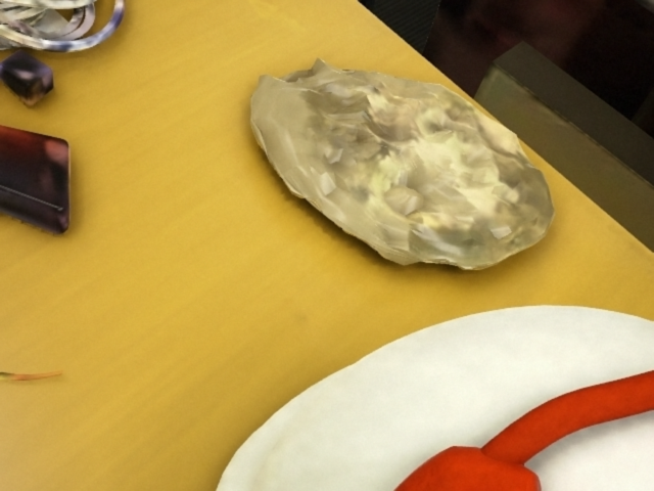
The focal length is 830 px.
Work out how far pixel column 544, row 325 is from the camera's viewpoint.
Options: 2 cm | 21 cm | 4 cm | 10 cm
21 cm
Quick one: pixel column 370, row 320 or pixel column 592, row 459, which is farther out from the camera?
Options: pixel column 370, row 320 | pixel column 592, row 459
pixel column 370, row 320
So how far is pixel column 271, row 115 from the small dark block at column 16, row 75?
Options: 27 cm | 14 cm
14 cm
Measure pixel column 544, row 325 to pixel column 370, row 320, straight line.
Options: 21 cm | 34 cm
21 cm
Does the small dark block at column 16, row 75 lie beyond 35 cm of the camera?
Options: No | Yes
Yes
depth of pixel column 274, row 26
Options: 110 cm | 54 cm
54 cm
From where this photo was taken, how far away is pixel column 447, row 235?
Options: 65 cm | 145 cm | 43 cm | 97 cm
43 cm
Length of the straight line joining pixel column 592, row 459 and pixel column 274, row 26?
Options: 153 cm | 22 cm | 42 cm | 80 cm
42 cm
